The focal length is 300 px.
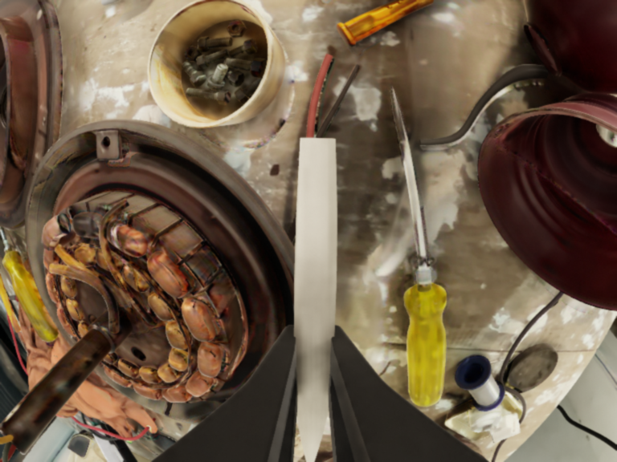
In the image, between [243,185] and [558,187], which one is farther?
[558,187]

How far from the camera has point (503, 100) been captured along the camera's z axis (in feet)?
0.400

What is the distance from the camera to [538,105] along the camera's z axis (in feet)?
0.389

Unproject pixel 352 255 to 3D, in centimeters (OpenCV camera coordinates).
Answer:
(2.4, 1.4, 16.3)

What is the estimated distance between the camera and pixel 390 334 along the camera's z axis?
7.06 inches

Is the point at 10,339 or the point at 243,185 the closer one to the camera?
the point at 243,185

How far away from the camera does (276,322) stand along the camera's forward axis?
136 mm

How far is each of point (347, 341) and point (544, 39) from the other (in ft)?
0.480

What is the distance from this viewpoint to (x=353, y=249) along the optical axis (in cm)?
16.1

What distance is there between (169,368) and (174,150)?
0.348 ft

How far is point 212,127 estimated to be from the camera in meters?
0.147

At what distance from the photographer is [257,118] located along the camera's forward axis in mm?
142

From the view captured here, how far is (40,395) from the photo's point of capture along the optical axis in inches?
2.62

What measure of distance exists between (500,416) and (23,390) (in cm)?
55.1

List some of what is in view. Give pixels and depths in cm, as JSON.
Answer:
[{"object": "copper wound stator", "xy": [147, 322], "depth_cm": 12.4}, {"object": "yellow screwdriver", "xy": [429, 338], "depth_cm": 15.0}, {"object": "off-white flat strip", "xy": [314, 167], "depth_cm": 6.1}, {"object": "dark round lid", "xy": [528, 370], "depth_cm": 17.2}]

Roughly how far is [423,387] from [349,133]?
15.9cm

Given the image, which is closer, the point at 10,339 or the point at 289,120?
the point at 289,120

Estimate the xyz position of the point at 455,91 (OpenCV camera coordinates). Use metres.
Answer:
(0.074, -0.070, 0.125)
